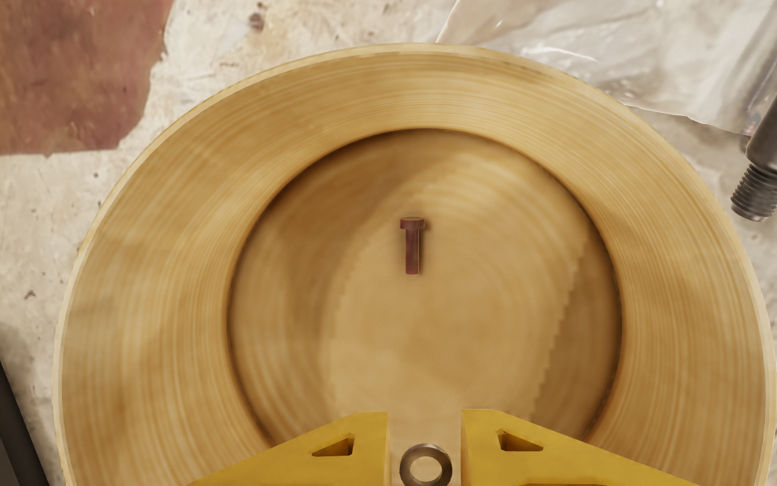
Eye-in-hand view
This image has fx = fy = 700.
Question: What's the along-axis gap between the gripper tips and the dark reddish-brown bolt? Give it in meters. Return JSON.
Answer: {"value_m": 0.129}

